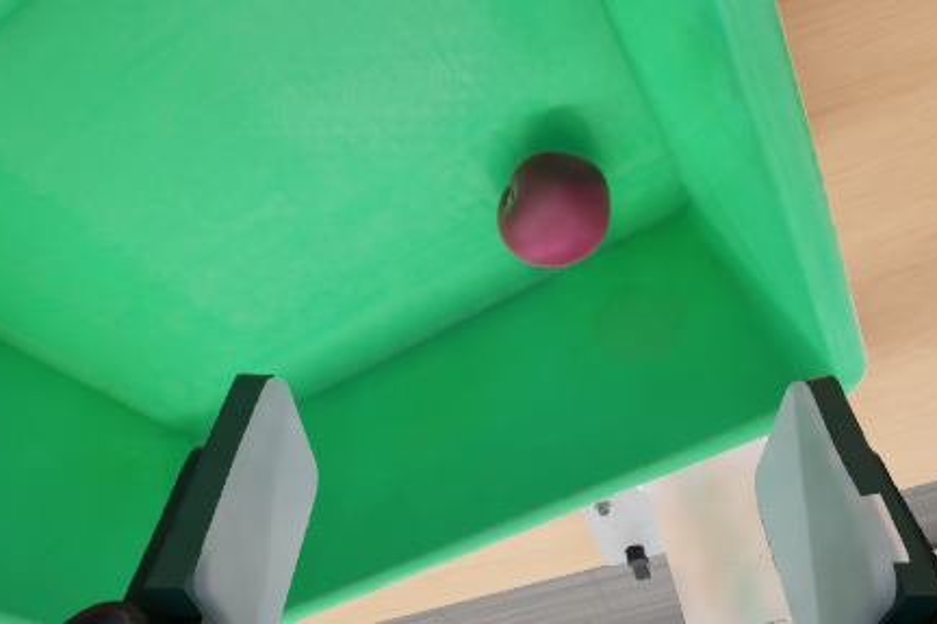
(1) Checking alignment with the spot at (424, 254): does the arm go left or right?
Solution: left
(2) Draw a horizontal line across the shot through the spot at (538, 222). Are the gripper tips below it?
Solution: yes
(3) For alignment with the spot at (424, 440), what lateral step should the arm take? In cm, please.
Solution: left: 6.0 cm
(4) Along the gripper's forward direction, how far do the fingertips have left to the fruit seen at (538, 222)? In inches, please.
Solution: 5.8 in
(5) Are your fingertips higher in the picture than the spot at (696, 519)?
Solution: yes
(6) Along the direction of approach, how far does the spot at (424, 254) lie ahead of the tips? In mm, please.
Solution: 192 mm
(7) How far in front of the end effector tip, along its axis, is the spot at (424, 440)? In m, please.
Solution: 0.131 m
